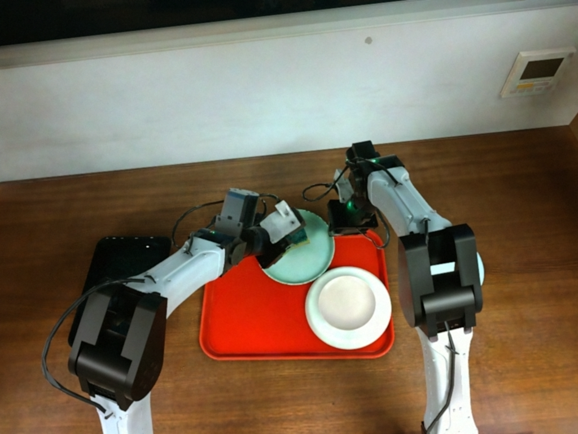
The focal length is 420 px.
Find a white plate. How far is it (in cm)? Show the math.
Position in the image: (355, 323)
Endpoints: (305, 307), (391, 307)
Size in pixels = 391 - 305 = 86 px
Actual size ~ 18.1 cm
Distance from the camera = focal length * actual size / size in pixels = 420 * 18.1 / 86 = 88.4 cm
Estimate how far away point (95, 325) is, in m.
0.49
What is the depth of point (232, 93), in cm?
97.1
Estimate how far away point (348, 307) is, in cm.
88.2
